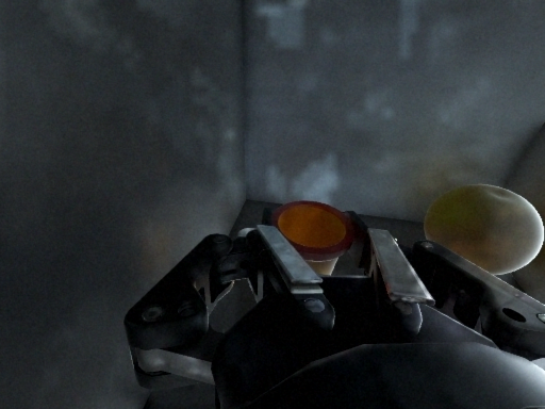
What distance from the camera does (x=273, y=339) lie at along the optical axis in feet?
0.228

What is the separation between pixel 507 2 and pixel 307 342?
0.776 ft

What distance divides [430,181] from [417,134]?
0.161 feet

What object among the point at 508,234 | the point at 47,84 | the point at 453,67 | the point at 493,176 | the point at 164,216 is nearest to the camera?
the point at 47,84

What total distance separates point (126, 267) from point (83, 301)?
0.062 feet

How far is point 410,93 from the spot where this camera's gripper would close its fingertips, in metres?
0.132

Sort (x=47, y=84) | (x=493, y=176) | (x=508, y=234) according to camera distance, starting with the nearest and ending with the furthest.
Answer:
1. (x=47, y=84)
2. (x=508, y=234)
3. (x=493, y=176)

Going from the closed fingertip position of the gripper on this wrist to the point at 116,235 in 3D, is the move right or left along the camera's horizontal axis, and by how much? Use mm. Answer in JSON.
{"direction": "left", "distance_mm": 79}

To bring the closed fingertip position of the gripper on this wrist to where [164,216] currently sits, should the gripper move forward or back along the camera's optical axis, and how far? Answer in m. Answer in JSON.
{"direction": "back", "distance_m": 0.057}

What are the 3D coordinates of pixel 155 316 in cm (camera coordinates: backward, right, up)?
(-7.3, -3.4, -3.3)

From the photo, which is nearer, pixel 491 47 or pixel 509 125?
pixel 491 47

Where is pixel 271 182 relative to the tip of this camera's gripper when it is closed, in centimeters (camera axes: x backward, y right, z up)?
(-8.7, -2.4, 3.4)

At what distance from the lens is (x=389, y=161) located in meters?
0.227

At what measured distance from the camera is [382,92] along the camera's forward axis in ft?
0.649

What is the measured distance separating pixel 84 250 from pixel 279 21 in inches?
7.70

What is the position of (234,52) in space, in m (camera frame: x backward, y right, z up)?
(-0.182, -0.028, 0.111)

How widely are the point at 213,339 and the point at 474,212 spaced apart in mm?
188

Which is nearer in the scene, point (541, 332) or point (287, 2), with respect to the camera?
point (541, 332)

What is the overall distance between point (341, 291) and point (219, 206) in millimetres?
127

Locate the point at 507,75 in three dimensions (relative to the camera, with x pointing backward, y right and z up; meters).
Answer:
(-0.179, 0.169, 0.093)

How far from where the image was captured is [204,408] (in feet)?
0.396

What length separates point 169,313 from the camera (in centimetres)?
7.4

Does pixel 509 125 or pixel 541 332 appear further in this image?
pixel 509 125

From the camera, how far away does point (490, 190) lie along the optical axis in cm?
18.2

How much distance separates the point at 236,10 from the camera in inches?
6.89

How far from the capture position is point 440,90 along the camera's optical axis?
19.0 cm

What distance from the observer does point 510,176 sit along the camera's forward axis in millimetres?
215
